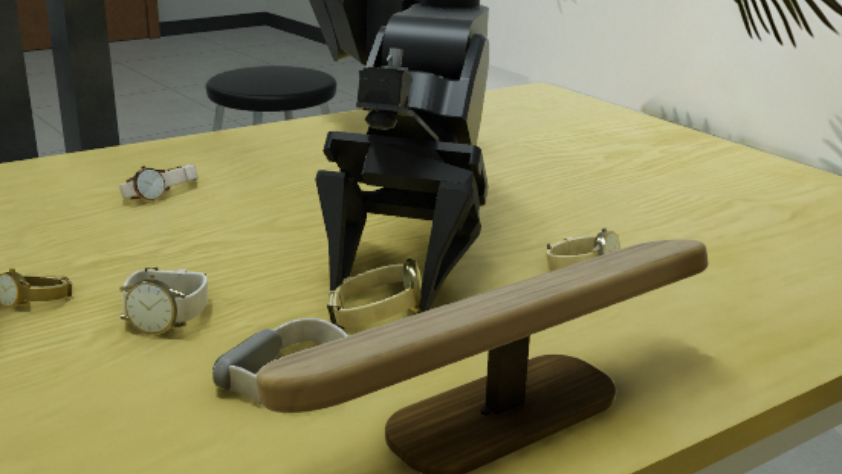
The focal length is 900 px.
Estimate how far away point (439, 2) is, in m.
0.65
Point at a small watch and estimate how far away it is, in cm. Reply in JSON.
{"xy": [35, 286], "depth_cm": 55.7}
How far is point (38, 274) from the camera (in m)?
0.60
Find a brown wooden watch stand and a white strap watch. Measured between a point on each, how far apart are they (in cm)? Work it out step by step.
Brown wooden watch stand: pixel (505, 331), depth ≈ 40.4 cm
White strap watch: pixel (145, 305), depth ≈ 52.7 cm
Offset in the image plane ≈ 19.8 cm
Depth offset = 52.7 − 40.4 = 12.3 cm
Straight-line distance = √(offset in the image plane² + depth offset²) = √(19.8² + 12.3²) = 23.3 cm
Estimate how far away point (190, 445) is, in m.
0.44
